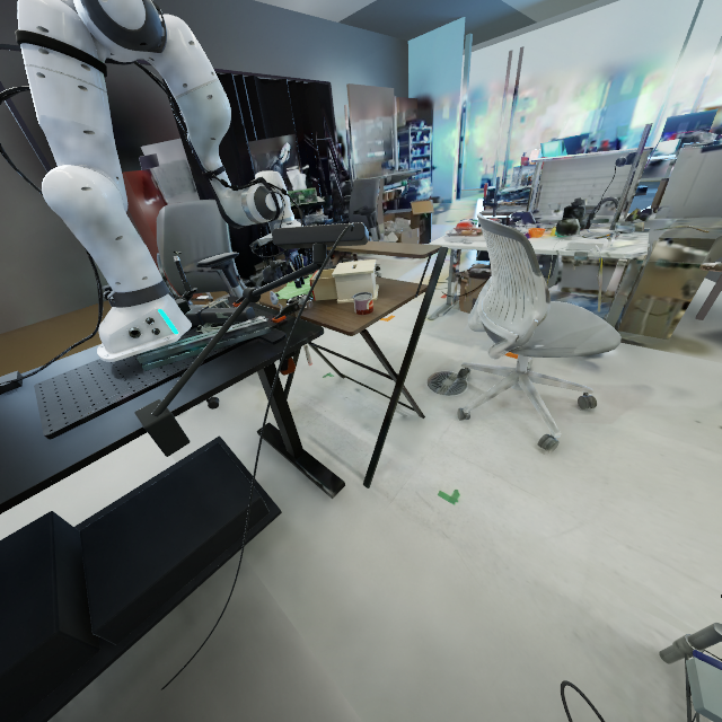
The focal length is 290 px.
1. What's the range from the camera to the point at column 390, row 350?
Maybe 206.4 centimetres.
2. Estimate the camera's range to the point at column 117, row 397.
Roughly 65.5 centimetres.
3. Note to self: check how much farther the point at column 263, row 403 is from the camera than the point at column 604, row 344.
Something like 66.0 centimetres.
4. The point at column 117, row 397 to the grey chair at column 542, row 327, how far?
My estimate is 146.4 centimetres.
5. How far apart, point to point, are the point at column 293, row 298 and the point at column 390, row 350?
That's roughly 108.8 centimetres.
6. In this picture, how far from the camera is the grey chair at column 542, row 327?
122.4 centimetres.
